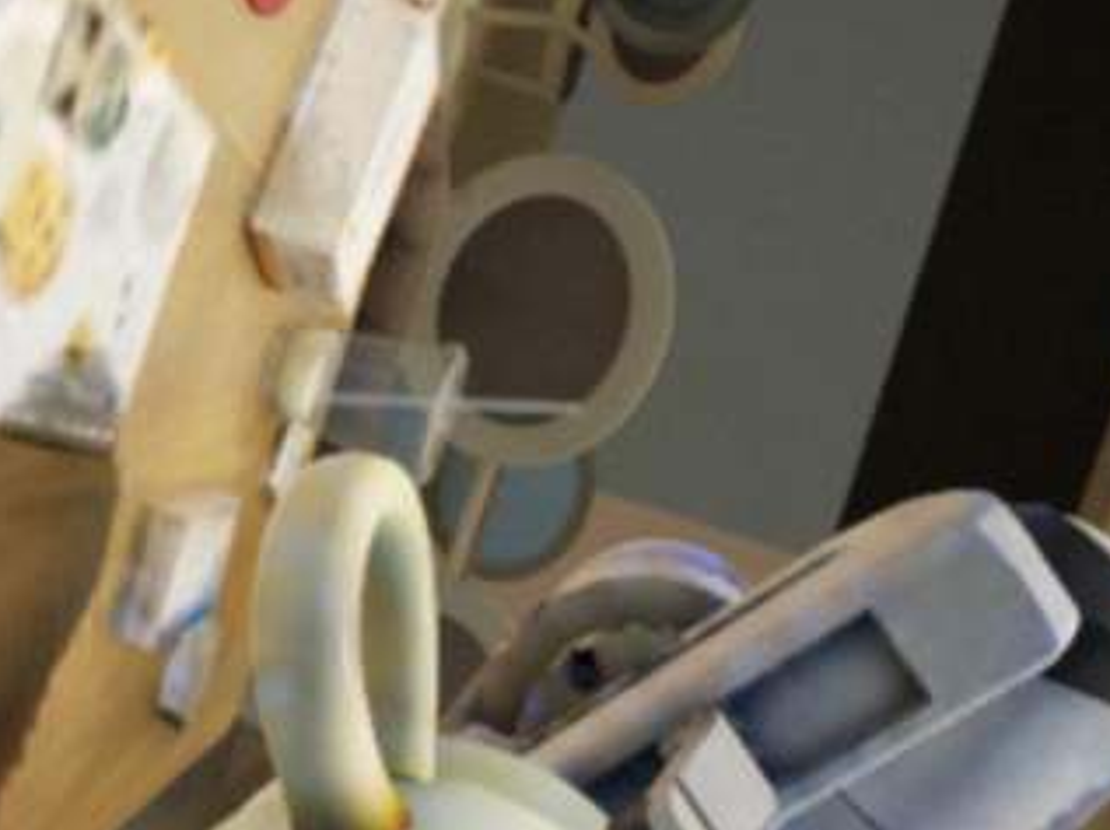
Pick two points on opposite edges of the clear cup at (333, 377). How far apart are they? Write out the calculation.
Physical span ≈ 10.2 cm
Edges: (273, 357), (423, 407)
Apparent span = √((423 − 273)² + (407 − 357)²) = 158 px
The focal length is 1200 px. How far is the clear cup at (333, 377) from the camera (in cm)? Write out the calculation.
Distance from the camera = focal length × physical span ÷ apparent span = 1200 × 10.2 ÷ 158 = 77.5 cm
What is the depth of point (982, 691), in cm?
23.6
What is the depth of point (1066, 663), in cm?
35.0
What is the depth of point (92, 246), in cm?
45.5
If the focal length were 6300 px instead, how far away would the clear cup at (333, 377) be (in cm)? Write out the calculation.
Distance from the camera = focal length × physical span ÷ apparent span = 6300 × 10.2 ÷ 158 = 406.7 cm
